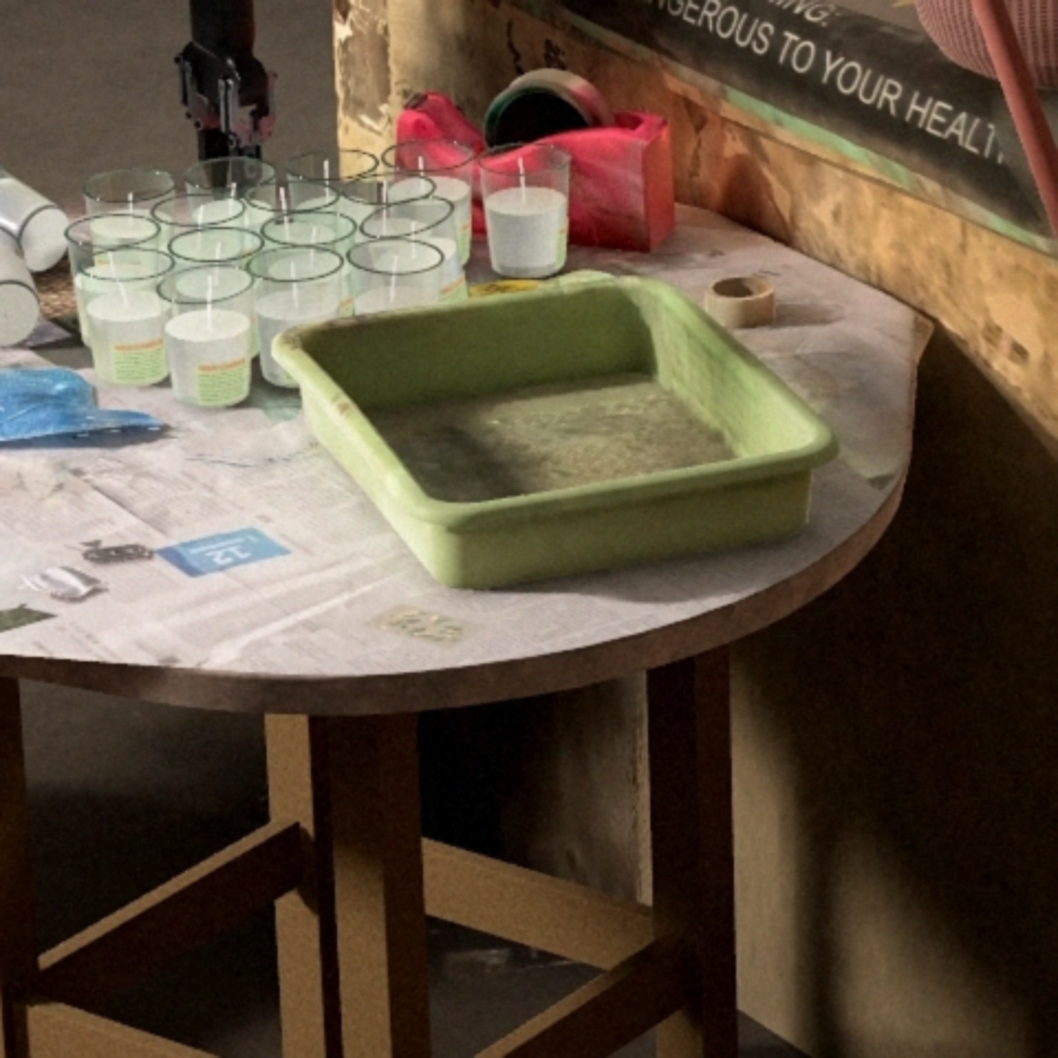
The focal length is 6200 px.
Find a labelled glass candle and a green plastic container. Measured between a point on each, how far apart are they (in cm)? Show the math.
Labelled glass candle: at (527, 221), depth ≈ 453.9 cm
Green plastic container: at (466, 424), depth ≈ 429.6 cm
Offset in the image plane ≈ 16.2 cm
Depth offset = 453.9 - 429.6 = 24.3 cm
Total distance = √(offset in the image plane² + depth offset²) = √(16.2² + 24.3²) = 29.2 cm
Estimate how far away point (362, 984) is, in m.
4.212
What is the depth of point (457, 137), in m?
4.653
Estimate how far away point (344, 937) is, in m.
4.208
